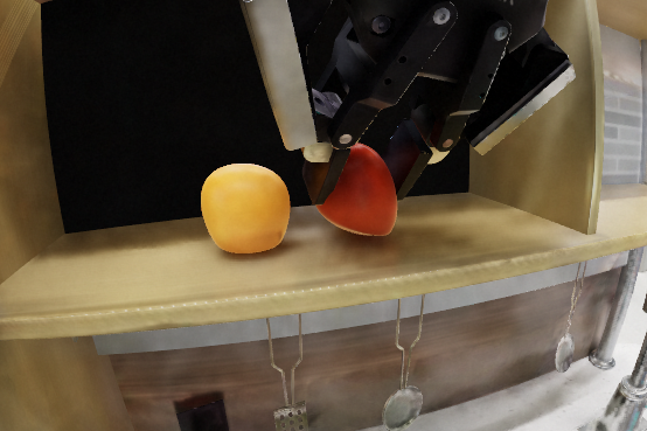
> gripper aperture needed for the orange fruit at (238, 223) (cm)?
3.8 centimetres.
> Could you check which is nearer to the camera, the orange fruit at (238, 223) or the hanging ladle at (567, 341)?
The orange fruit.
